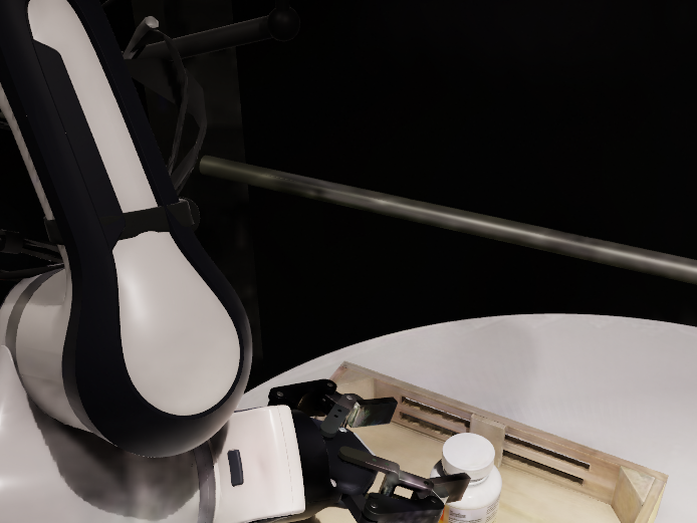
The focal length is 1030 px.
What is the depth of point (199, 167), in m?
1.68
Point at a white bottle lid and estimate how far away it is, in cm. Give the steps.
Location: (471, 448)
Endpoints: (443, 450), (493, 460)
Span in the image = sqrt((493 - 443)^2 + (460 - 450)^2) = 51 px
Actual span: about 3.9 cm
Depth = focal length * actual span / span in the image = 1030 * 3.9 / 51 = 78.8 cm
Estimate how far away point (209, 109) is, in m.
1.66
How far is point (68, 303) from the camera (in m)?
0.50
